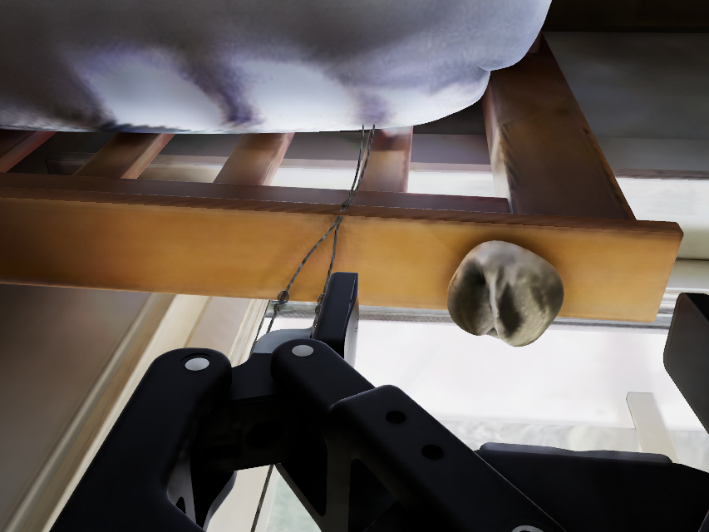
Can you tell how far the spot at 682,198 is from the camera? [millimetres]
Answer:
555 millimeters
Can you tell how far the spot at 460,186 is from the camera? [millimetres]
Answer:
576 millimeters
Can you tell how far the spot at 544,233 is from the camera? [millimetres]
Answer:
343 millimeters
